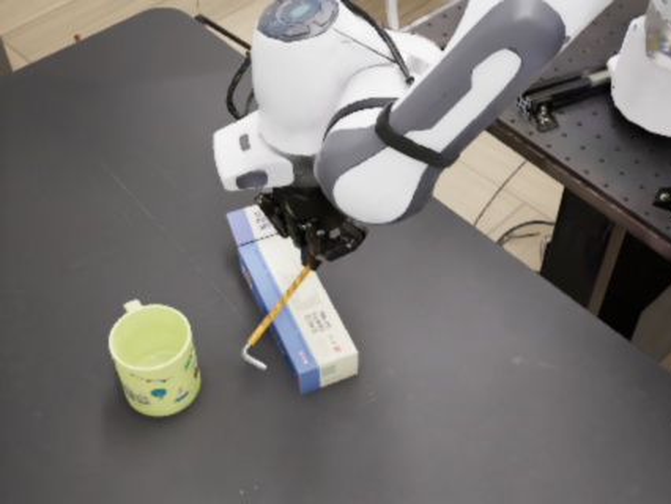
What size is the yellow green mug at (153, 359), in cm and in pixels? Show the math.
Real span ≈ 12.3 cm
Opposite edges: (143, 307), (165, 415)
Span in pixels = sqrt((165 - 143)^2 + (415 - 307)^2) = 110 px
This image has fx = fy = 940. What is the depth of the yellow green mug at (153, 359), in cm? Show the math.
Depth = focal length * real span / span in pixels = 940 * 12.3 / 110 = 105.1 cm
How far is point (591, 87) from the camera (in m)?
1.209
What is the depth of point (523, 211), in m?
2.327
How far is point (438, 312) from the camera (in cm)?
116.2
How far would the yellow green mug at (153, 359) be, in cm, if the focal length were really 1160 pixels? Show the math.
Depth = focal length * real span / span in pixels = 1160 * 12.3 / 110 = 129.7 cm
